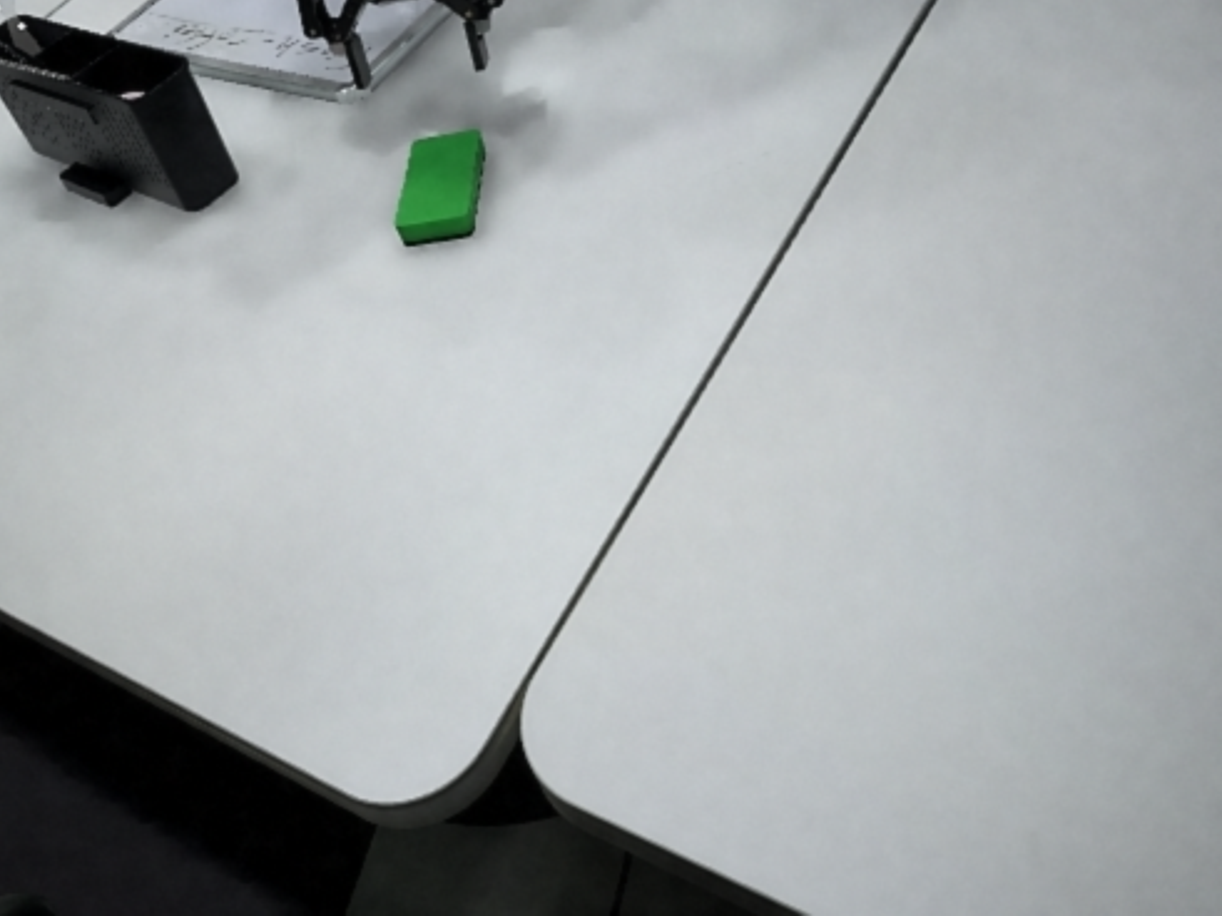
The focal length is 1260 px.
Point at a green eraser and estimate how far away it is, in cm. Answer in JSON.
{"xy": [426, 210], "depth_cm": 89.0}
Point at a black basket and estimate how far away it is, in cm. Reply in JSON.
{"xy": [172, 118], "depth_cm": 95.6}
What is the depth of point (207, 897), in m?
0.88
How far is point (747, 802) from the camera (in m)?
0.55
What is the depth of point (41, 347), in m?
0.94
